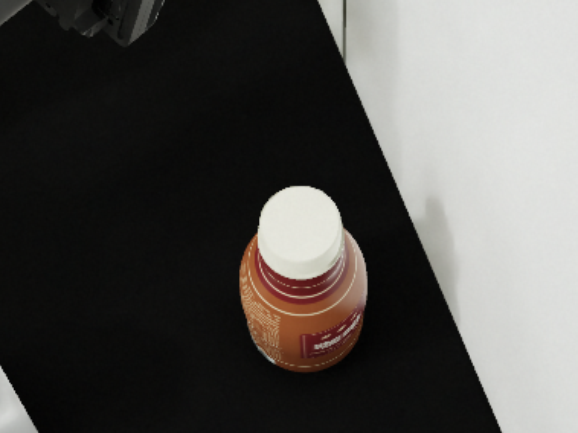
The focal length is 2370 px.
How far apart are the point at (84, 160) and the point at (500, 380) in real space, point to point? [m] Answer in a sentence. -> Taking depth into account, the point at (84, 160) and the point at (500, 380) are 0.25 m apart.
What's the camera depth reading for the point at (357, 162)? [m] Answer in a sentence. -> The point at (357, 162) has a depth from the camera of 1.21 m.
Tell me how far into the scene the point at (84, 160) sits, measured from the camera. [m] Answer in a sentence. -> In this image, the depth of the point at (84, 160) is roughly 1.21 m.
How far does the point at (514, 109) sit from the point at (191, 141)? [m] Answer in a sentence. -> The segment joining the point at (191, 141) and the point at (514, 109) has a length of 0.38 m.
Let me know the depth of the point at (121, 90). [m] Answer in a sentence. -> From where the picture was taken, the point at (121, 90) is about 1.22 m away.
